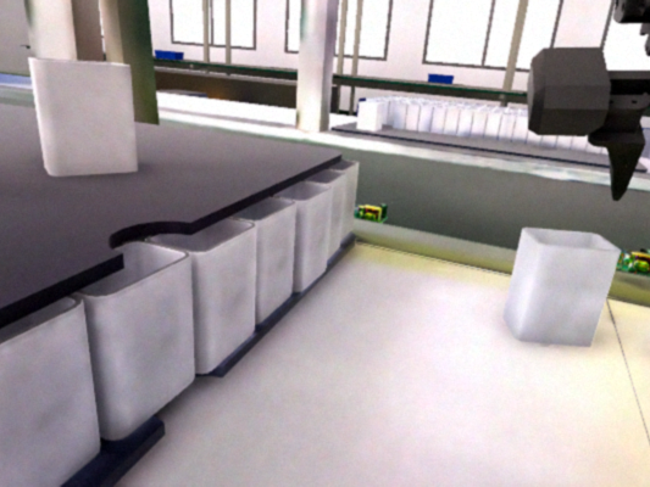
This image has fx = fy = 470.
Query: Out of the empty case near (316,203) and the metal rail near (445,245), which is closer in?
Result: The empty case.
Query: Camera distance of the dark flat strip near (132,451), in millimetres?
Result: Around 137 millimeters.
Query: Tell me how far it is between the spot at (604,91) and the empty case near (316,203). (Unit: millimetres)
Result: Around 172 millimeters.
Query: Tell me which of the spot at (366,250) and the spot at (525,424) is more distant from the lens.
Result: The spot at (366,250).
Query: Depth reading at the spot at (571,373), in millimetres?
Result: Around 195 millimeters.
